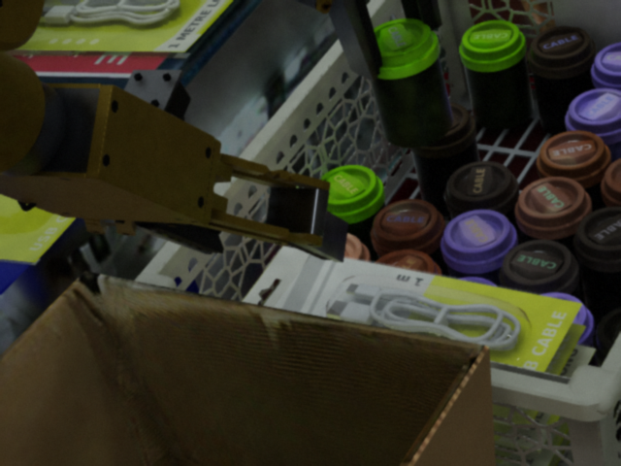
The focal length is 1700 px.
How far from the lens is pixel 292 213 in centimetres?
82.3

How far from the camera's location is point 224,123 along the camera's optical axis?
3.839 feet

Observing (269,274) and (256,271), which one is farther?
(256,271)

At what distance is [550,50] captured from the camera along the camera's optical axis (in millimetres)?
1269

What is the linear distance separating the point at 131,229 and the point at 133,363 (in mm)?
228

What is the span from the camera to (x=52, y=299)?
104.0 centimetres

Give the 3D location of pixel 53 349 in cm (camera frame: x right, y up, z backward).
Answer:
(-15.2, -6.9, -101.1)

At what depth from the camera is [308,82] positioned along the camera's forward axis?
1.183 metres

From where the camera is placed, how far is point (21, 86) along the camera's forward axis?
674 millimetres

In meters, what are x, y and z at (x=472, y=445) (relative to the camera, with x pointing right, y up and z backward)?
(0.083, -0.109, -0.877)

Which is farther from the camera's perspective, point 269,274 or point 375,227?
point 375,227

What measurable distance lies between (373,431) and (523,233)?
240 millimetres

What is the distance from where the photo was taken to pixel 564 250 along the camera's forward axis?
42.90 inches

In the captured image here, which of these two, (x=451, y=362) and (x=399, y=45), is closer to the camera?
(x=451, y=362)

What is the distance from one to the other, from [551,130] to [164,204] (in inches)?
24.44

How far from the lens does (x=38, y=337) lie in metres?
1.000

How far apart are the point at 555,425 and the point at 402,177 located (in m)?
0.407

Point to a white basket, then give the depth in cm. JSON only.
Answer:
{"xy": [587, 389], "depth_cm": 89.5}

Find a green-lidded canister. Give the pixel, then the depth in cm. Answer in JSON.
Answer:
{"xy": [405, 53], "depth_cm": 108.3}
